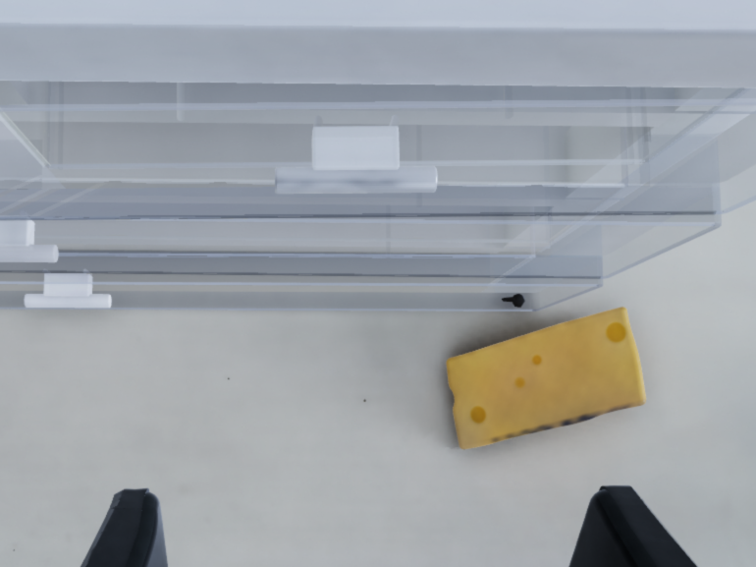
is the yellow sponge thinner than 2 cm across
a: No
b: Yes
a
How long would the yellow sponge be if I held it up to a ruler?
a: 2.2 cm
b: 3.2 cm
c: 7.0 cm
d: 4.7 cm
c
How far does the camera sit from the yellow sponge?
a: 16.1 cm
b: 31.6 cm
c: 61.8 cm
b
